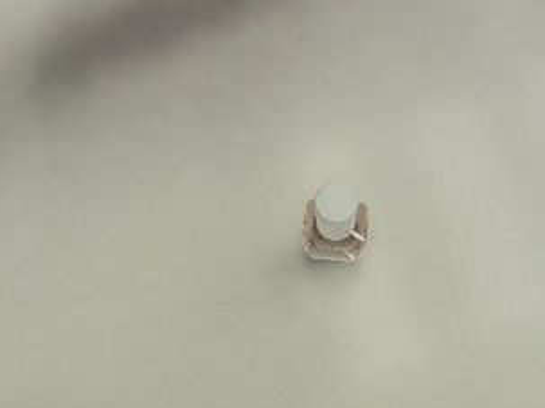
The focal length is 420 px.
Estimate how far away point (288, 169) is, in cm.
21.2
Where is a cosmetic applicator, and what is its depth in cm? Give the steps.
Location: (342, 212)
Endpoints: (315, 211), (357, 211)
Span in pixels = 357 - 315 = 42 px
Physical span ≈ 1.4 cm
Depth = focal length × physical span / span in pixels = 420 × 1.4 / 42 = 14.0 cm
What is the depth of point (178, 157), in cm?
21.9
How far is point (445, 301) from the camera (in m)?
0.190
